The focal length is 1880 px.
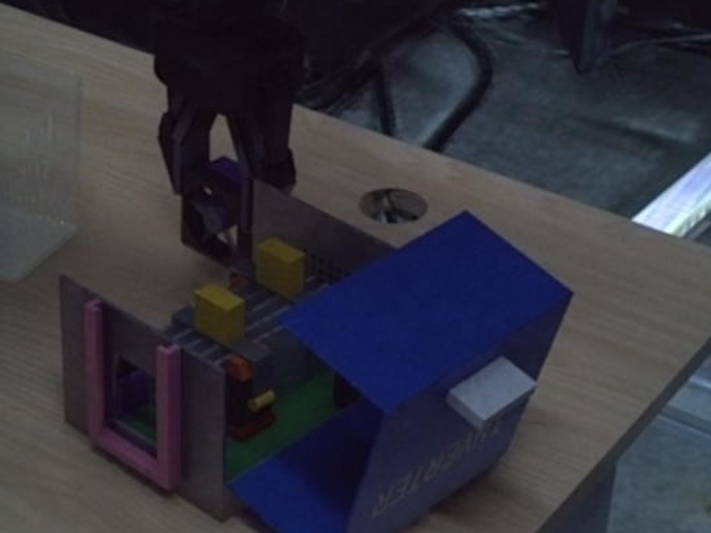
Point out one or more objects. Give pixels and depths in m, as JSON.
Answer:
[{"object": "clip", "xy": [221, 322], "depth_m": 1.040}, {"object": "case", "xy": [444, 386], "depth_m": 0.935}]

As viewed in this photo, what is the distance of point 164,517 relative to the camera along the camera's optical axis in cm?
102.8

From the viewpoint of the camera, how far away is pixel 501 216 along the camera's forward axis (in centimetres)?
132.1

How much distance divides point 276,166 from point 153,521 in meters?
0.26

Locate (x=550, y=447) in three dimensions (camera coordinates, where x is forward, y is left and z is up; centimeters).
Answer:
(109.8, -11.4, -10.6)

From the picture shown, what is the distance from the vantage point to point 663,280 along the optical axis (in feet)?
4.13

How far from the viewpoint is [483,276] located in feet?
3.25

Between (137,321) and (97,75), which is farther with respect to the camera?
(97,75)

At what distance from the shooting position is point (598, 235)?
1305 millimetres

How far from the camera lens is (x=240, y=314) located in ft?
3.42

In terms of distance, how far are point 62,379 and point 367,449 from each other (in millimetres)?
202

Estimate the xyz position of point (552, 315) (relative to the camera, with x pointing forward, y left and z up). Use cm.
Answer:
(99.3, -10.4, -2.6)

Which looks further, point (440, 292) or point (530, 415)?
point (530, 415)

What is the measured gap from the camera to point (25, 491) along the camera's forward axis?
1.04 metres

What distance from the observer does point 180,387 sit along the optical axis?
1002mm

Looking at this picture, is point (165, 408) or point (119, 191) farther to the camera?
point (119, 191)

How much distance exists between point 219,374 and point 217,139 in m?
0.45

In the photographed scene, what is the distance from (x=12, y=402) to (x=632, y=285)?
418mm
